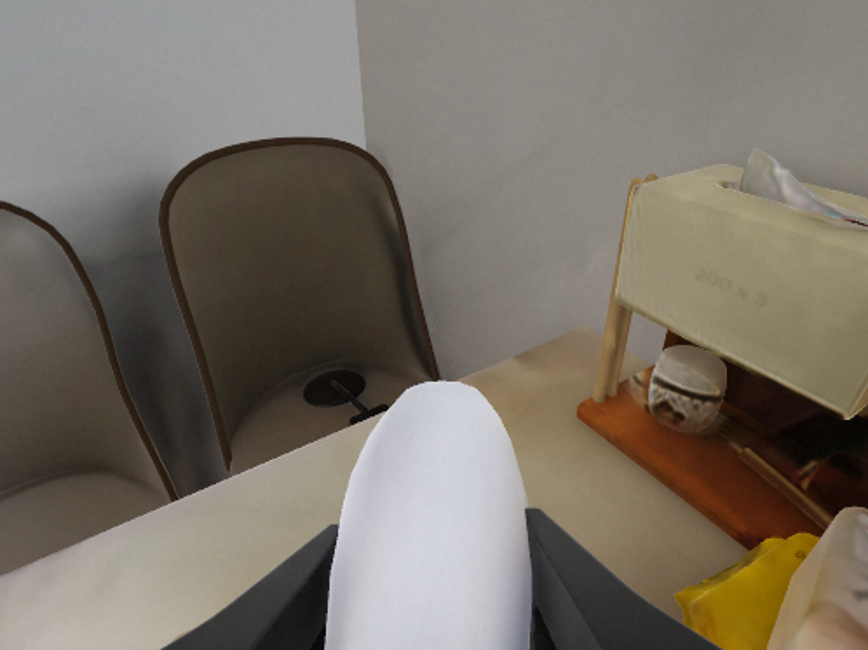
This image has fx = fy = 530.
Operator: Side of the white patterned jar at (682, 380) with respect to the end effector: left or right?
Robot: right
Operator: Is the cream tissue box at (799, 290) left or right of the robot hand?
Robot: right
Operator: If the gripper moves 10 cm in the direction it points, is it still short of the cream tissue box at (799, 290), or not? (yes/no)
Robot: Yes.
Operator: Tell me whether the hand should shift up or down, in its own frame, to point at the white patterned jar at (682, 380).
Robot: down
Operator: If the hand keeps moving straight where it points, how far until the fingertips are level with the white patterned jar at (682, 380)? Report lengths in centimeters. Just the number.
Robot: 36
